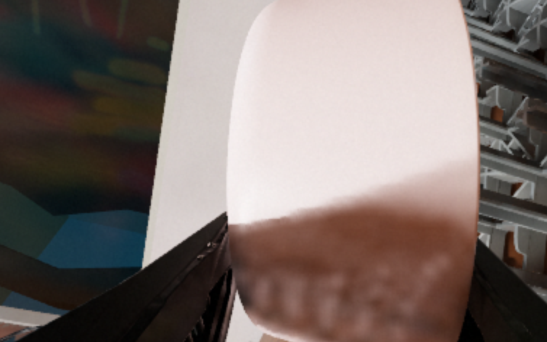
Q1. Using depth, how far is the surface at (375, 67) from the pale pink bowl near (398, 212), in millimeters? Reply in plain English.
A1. The actual distance between the surface at (375, 67) and the pale pink bowl near (398, 212) is close to 27 millimeters.

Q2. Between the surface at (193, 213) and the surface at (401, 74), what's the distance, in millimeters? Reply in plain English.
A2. Between the surface at (193, 213) and the surface at (401, 74), the distance is 839 millimeters.

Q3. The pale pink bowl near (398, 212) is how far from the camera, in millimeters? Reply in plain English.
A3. Looking through the camera, the pale pink bowl near (398, 212) is about 64 millimeters away.

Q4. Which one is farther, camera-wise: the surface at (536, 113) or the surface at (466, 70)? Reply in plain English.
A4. Comparing the surface at (466, 70) and the surface at (536, 113), the more distant object is the surface at (536, 113).

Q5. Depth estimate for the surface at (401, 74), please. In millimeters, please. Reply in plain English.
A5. The estimated depth of the surface at (401, 74) from the camera is 65 millimeters.

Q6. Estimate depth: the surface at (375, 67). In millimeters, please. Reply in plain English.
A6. In camera coordinates, the surface at (375, 67) has a depth of 67 millimeters.

